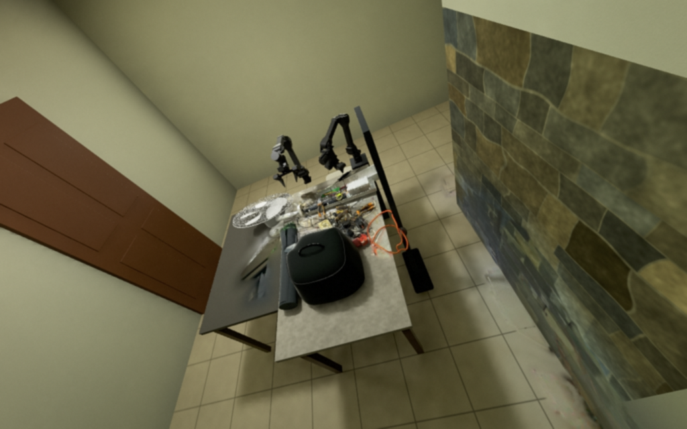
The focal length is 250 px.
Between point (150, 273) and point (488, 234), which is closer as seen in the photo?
point (488, 234)

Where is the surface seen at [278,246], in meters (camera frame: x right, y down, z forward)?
(-0.473, 0.230, 1.774)

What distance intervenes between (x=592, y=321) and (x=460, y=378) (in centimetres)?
81.1

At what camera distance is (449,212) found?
87.67 inches

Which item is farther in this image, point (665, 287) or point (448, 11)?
point (448, 11)

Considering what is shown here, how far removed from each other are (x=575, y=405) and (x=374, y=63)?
3.337 meters

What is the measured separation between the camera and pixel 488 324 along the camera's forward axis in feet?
5.203

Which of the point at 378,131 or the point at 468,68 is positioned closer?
the point at 468,68

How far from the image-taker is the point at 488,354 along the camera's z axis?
1.487 m

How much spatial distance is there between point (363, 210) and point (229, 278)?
3.525 ft

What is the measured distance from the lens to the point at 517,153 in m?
1.039

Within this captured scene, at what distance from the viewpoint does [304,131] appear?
11.234 ft

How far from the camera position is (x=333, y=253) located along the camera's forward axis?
3.981ft

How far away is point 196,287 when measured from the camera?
2561 mm

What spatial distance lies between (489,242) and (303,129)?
267.2 centimetres

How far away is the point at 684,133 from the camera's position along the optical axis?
47.5 cm

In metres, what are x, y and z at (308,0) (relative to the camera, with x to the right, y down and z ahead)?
(-0.352, -2.144, 2.453)

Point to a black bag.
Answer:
(320, 279)
